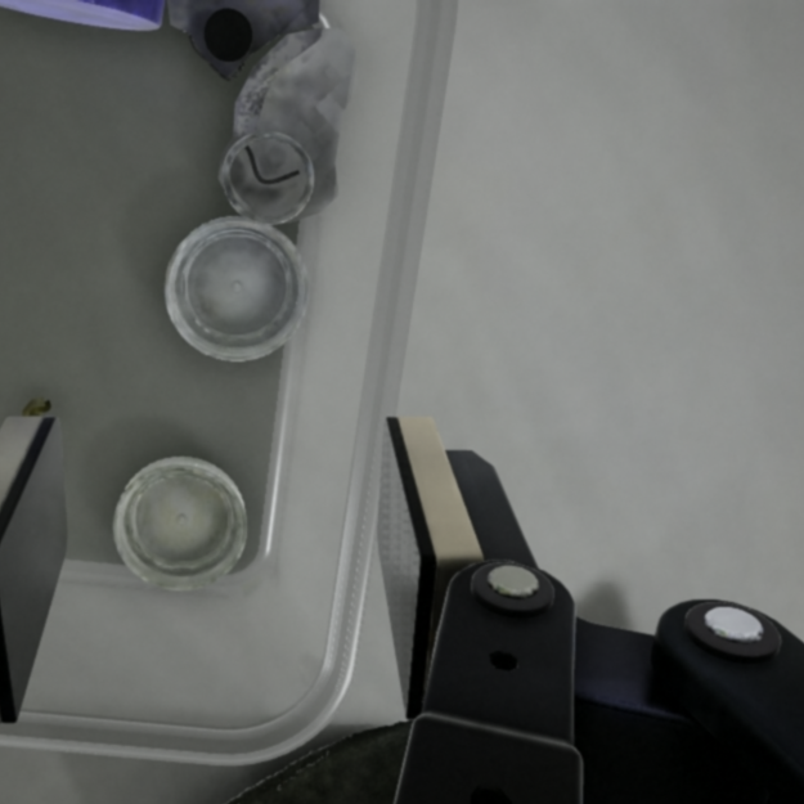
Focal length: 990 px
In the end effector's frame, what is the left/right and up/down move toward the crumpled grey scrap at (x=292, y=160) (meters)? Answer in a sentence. You point straight at the crumpled grey scrap at (x=292, y=160) after moving 0.012 m to the right and 0.025 m up.
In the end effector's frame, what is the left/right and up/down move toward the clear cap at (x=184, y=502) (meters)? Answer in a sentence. You point straight at the clear cap at (x=184, y=502) after moving 0.013 m to the left and 0.057 m down.
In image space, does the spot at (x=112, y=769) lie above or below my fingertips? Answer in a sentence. The spot at (x=112, y=769) appears below the fingertips in the photo.
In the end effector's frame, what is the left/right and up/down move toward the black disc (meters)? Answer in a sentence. You point straight at the black disc after moving 0.003 m to the left and 0.051 m up.
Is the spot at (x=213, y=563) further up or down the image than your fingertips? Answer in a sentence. In the image, the spot at (x=213, y=563) appears further down.
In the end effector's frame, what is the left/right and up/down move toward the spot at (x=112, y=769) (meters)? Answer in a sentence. You point straight at the spot at (x=112, y=769) after moving 0.034 m to the left and 0.133 m down.
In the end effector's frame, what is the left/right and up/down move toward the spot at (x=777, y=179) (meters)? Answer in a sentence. You point straight at the spot at (x=777, y=179) after moving 0.126 m to the right and 0.017 m up.
